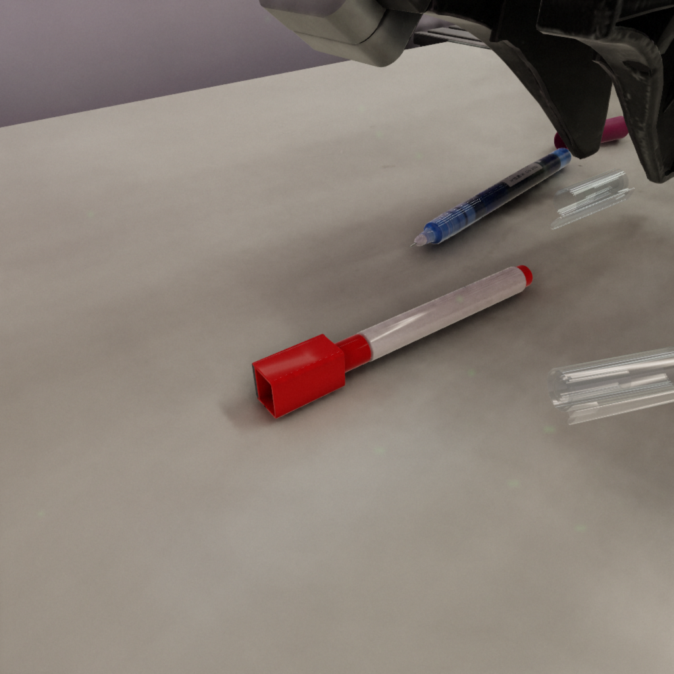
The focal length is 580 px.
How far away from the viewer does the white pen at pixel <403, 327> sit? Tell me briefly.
That's 17.7 cm.
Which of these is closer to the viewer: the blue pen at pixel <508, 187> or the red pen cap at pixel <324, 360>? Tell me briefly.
The red pen cap is in front.
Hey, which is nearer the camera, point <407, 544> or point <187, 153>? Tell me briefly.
Pretty sure it's point <407, 544>.
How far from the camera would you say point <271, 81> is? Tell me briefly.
Approximately 48.3 cm.
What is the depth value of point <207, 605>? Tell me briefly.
About 11.9 cm.
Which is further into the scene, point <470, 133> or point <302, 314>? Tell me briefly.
Point <470, 133> is deeper.
